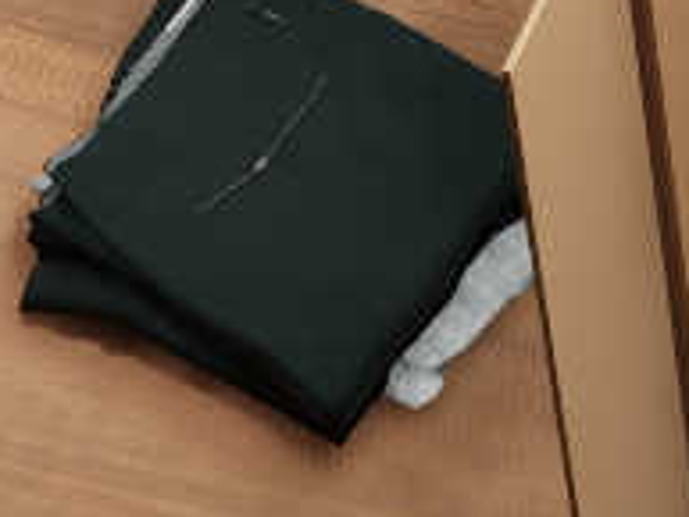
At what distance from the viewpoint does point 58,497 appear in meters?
4.478

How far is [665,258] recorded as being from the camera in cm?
405.6

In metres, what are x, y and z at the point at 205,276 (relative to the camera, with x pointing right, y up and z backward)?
(-0.085, -0.011, -4.476)

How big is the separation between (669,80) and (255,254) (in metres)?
0.612

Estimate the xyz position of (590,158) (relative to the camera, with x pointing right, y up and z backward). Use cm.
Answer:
(13.0, 5.3, -387.2)

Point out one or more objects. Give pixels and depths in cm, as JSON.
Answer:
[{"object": "folded black clothes", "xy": [255, 119], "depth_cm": 453.9}, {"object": "folded light clothes", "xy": [455, 322], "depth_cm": 450.1}]

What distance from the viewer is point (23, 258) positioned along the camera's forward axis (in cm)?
457.9

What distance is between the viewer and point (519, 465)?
445.4 centimetres

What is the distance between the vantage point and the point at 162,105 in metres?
4.539

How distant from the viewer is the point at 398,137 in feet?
14.837

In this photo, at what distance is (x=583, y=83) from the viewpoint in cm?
382.1

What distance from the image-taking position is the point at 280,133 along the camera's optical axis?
178.21 inches
